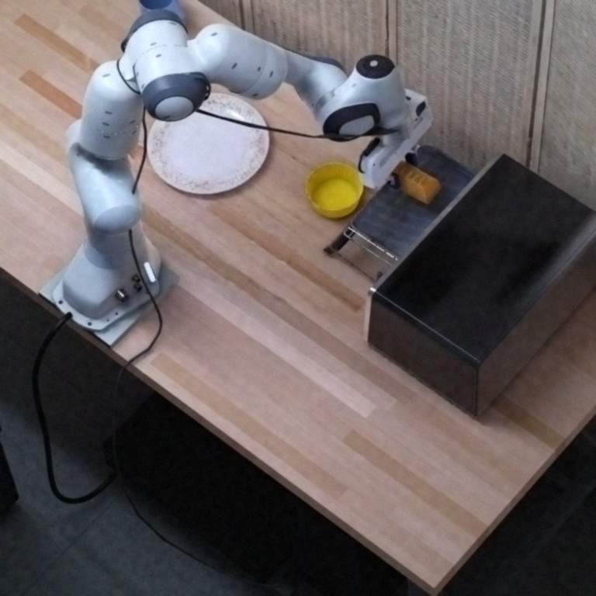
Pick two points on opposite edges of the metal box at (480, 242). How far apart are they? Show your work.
True size: about 45.8 cm
Edges: (382, 352), (540, 176)
Size in the image = sqrt((540 - 382)^2 + (352 - 176)^2) = 237 px
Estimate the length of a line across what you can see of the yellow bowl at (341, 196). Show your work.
True size: about 11.6 cm
Edges: (323, 165), (348, 214)
Size in the image = sqrt((348 - 323)^2 + (214 - 165)^2) = 55 px
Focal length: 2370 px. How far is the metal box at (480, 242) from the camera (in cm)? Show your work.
Distance = focal length * true size / size in the image = 2370 * 45.8 / 237 = 458.0 cm
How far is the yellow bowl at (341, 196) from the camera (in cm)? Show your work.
Distance = focal length * true size / size in the image = 2370 * 11.6 / 55 = 499.9 cm
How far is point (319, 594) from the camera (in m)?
5.247
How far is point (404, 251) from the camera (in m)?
4.516
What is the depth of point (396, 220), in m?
4.678
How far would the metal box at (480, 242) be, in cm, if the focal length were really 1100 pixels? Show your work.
Distance = focal length * true size / size in the image = 1100 * 45.8 / 237 = 212.6 cm
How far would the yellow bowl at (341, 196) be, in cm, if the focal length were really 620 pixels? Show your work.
Distance = focal length * true size / size in the image = 620 * 11.6 / 55 = 130.8 cm
